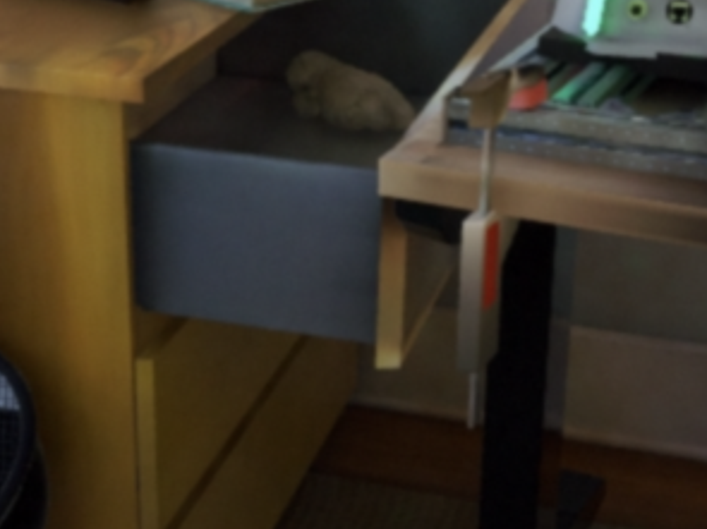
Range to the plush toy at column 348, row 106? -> roughly 1.90 m
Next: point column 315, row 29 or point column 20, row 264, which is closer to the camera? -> point column 20, row 264
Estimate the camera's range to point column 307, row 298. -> roughly 1.40 m
